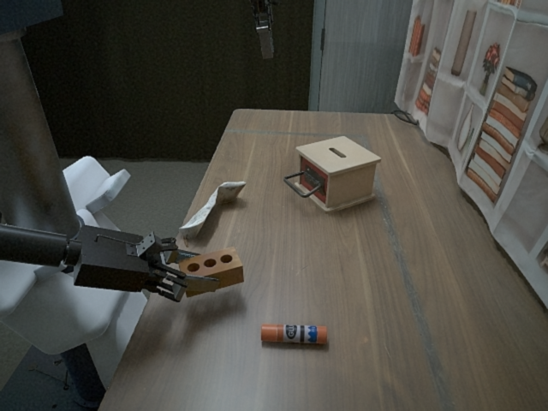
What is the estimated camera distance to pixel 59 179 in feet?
2.783

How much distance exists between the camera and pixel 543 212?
2.349 ft

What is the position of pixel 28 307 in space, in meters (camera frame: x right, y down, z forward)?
(-0.542, 0.226, 0.891)

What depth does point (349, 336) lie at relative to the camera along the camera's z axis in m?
0.658

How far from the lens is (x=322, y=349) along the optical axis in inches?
25.02

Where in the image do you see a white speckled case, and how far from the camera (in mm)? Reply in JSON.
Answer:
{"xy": [193, 228], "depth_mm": 835}

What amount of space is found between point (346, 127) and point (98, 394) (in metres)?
1.133

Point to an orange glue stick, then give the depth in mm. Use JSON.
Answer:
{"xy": [300, 334], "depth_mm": 632}

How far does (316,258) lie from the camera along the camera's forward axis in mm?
818

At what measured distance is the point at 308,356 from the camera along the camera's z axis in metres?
0.625

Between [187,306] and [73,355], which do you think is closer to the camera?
[187,306]

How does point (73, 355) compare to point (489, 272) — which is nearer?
point (489, 272)

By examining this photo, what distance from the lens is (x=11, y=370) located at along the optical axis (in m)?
1.573

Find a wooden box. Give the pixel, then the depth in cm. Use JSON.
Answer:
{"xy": [360, 169], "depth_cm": 94.1}

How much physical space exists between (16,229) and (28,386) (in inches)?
37.65

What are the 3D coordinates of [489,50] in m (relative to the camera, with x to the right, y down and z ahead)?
(0.506, -0.363, 0.948)

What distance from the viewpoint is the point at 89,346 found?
41.20 inches

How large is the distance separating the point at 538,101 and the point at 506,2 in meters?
0.289

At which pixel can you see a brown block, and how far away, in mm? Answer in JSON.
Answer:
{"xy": [207, 265], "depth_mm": 696}

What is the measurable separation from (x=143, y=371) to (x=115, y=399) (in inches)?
2.06

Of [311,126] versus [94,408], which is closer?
[94,408]

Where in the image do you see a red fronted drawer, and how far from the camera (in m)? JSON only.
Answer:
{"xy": [317, 185], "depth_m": 0.954}
